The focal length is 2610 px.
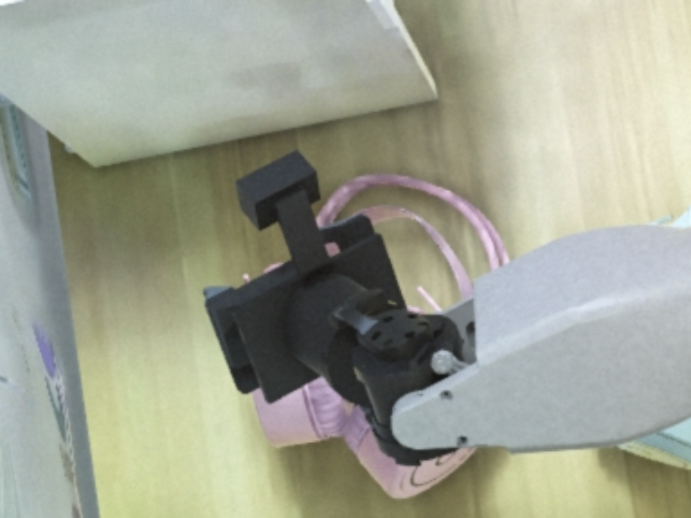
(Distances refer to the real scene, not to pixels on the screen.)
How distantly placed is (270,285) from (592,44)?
34.0 centimetres

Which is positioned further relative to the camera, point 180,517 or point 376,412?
point 180,517

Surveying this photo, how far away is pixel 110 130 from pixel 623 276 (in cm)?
44.9

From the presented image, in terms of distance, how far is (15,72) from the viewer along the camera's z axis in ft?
5.066

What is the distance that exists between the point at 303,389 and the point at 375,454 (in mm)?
62

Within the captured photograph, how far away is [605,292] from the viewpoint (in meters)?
1.383

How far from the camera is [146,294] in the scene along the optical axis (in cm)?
178.2

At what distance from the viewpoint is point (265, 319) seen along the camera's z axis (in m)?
1.537

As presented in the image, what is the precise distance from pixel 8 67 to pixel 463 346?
0.314 metres

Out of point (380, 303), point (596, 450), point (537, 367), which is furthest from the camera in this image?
point (596, 450)

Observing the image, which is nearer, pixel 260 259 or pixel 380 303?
pixel 380 303

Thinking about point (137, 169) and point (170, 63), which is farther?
point (137, 169)

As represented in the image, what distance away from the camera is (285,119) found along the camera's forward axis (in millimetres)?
1760

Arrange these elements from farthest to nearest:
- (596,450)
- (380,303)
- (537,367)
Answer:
1. (596,450)
2. (380,303)
3. (537,367)

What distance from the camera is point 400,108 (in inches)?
69.95

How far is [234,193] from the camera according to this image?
1785mm

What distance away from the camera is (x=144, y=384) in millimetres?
1772

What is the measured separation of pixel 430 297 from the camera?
1.751 metres

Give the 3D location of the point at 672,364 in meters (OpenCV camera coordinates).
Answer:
(0.174, 0.056, 1.392)

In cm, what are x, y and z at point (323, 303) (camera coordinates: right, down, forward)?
(-1.3, 2.6, 151.4)

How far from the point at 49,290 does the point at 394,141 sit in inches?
10.45

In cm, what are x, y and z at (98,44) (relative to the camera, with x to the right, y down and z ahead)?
(-14.4, -12.5, 151.4)

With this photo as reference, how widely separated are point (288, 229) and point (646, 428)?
24.5 cm
